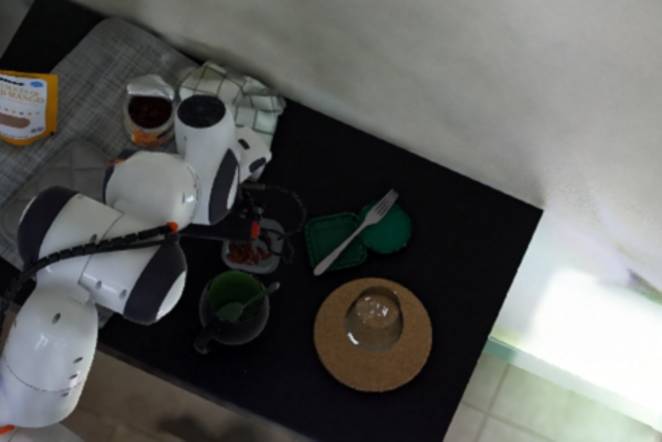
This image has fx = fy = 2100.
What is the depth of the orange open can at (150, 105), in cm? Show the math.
Real size ≈ 11.4 cm
Edges: (150, 75), (150, 146)
Size in the image = 146 - 75 = 71 px
Depth = focal length · real size / size in the image = 2100 · 11.4 / 71 = 337.2 cm
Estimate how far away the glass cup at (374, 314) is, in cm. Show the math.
Real size ≈ 10.3 cm
Edges: (374, 285), (374, 352)
Size in the image = 352 - 285 = 67 px
Depth = focal length · real size / size in the image = 2100 · 10.3 / 67 = 322.8 cm
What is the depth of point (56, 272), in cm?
256.4
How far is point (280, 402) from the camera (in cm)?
319.2
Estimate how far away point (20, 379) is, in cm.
258.2
